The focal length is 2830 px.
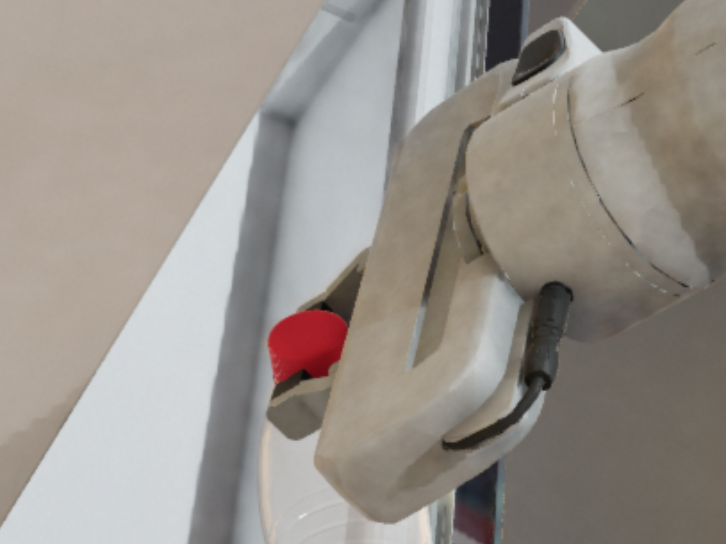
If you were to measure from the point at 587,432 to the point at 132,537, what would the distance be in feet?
4.297

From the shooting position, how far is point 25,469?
3.910 ft

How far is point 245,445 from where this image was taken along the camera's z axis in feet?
5.723

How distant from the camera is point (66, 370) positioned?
115.3cm

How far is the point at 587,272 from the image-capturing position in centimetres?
94.8

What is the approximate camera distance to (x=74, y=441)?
1.681 meters

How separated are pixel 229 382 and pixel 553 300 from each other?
0.849 metres

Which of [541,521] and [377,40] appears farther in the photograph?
[541,521]

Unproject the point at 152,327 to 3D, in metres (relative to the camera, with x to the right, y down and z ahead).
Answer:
(-0.133, 0.035, 1.783)

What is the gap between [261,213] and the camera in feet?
6.273

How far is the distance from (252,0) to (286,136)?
0.956 m

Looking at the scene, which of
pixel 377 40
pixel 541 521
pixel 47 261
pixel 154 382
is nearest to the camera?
pixel 47 261

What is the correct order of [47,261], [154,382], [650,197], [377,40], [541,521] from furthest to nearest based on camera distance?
[541,521] > [377,40] > [154,382] > [47,261] > [650,197]

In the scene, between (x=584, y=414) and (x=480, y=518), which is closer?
(x=480, y=518)

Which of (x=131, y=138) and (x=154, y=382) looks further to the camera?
(x=154, y=382)

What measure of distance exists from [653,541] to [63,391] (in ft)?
5.710

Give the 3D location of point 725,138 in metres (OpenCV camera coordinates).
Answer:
(0.116, -0.043, 0.910)

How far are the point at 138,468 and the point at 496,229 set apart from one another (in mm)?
768

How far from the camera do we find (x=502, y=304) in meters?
0.952

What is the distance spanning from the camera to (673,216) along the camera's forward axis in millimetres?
932

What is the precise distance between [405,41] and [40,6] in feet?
2.789

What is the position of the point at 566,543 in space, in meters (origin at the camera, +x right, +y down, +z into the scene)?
(0.199, 0.265, 2.773)

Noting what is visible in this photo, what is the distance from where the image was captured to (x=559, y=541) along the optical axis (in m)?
2.769
